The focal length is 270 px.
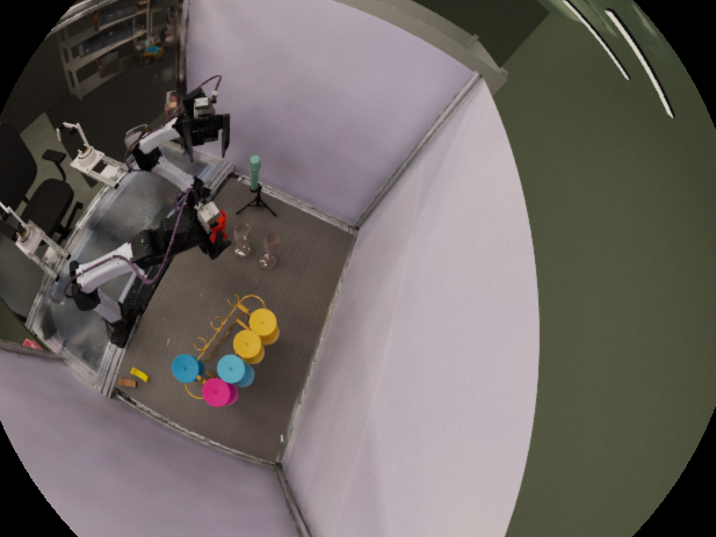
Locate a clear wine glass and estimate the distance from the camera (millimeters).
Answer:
(240, 232), 992 millimeters

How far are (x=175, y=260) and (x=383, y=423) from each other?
39.78 inches

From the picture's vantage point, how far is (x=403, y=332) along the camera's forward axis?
1.649 ft

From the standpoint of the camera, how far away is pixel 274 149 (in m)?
1.072

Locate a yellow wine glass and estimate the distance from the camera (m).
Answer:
(259, 320), 0.679 m

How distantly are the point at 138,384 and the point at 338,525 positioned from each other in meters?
0.870

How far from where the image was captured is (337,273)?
47.73 inches

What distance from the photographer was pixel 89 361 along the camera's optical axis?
2.027 ft

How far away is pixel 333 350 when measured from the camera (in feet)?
2.921

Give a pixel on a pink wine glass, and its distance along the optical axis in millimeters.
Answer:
[217,393], 562 millimeters

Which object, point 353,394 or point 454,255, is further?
point 353,394

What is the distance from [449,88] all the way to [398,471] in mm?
960

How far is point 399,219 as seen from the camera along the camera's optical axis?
822 mm

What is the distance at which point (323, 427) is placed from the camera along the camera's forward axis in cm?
65.3

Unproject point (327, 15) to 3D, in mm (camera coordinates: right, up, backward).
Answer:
(-86, 747, -530)

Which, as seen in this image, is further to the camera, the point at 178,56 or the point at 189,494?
the point at 178,56

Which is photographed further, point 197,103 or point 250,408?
point 250,408

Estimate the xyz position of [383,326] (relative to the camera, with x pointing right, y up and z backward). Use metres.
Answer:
(0.059, -0.133, -0.600)

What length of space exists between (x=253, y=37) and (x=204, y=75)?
31.0 cm

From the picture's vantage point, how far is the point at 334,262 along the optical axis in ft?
4.029

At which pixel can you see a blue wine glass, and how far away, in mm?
[182,364], 552 mm
